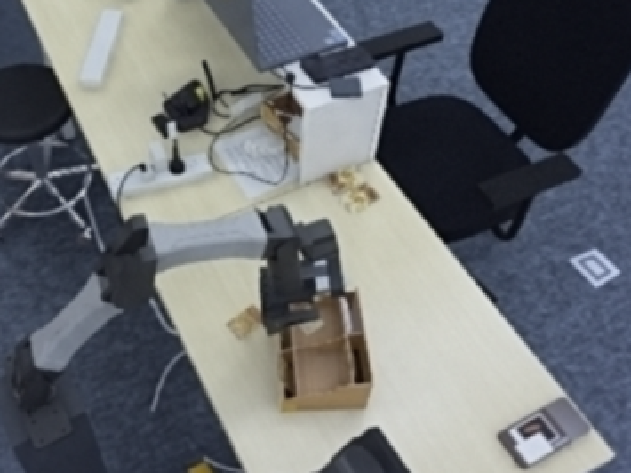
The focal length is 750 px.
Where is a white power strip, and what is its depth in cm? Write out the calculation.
Position in the image: (189, 171)
Endpoints: (147, 145), (202, 178)
Size in pixels = sqrt((202 - 147)^2 + (178 - 145)^2) = 64 px
Physical size ≈ 14.6 cm
Distance from the camera = focal length * physical size / size in pixels = 750 * 14.6 / 64 = 171.1 cm
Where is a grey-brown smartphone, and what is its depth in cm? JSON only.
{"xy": [551, 436], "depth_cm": 132.9}
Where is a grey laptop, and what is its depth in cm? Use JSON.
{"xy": [276, 15], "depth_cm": 172.9}
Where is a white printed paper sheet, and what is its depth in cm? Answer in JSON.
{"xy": [246, 164], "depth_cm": 176.7}
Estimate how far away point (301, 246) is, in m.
1.232
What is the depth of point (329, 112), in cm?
158.7
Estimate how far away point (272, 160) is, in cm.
177.5
